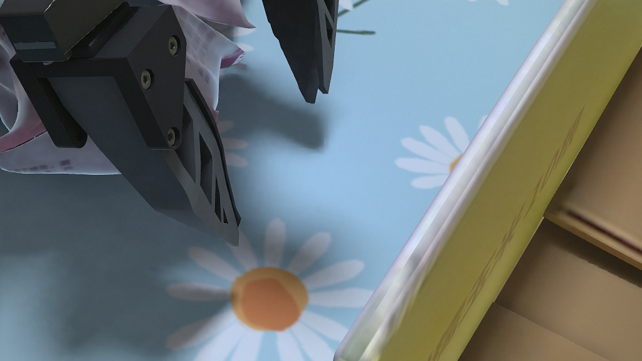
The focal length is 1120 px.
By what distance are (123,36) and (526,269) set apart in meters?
0.177

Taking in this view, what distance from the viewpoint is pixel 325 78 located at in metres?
0.408

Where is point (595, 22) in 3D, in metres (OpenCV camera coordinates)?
(0.076, -0.044, 0.311)

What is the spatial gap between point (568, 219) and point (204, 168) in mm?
140

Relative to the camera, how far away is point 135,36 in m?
0.289

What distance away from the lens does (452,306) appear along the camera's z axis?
28.2 cm

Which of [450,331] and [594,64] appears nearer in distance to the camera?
[450,331]

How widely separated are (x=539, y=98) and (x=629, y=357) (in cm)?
13.7

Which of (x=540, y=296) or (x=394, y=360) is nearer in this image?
(x=394, y=360)

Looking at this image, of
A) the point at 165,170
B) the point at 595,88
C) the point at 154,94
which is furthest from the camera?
the point at 595,88

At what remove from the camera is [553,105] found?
0.300m

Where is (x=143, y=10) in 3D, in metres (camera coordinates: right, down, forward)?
(-0.047, -0.045, 0.299)

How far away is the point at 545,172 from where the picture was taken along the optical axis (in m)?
0.340

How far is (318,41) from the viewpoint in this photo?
15.67 inches

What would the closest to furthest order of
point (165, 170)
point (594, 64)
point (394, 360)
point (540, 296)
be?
point (394, 360)
point (165, 170)
point (594, 64)
point (540, 296)

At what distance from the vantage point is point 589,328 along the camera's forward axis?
38.3 centimetres

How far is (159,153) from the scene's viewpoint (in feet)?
1.009

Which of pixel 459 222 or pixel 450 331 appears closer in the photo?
pixel 459 222

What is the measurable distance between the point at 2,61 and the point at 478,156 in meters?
0.210

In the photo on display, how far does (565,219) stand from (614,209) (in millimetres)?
20

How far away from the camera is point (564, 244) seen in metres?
0.408

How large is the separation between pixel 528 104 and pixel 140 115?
0.101 meters

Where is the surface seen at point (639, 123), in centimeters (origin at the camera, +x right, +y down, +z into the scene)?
(12.3, -2.2, 43.3)
